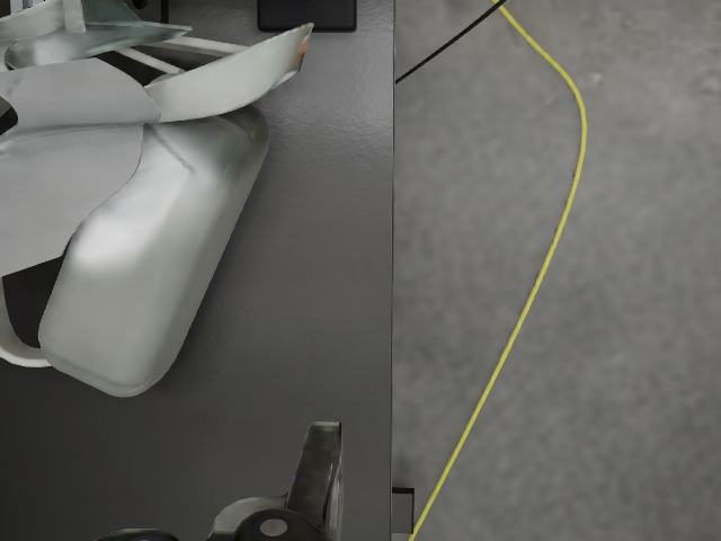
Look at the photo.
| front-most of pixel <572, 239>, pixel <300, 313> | Pixel <300, 313>. |
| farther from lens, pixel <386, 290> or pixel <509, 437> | Pixel <509, 437>. |
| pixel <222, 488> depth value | 0.5 metres. |
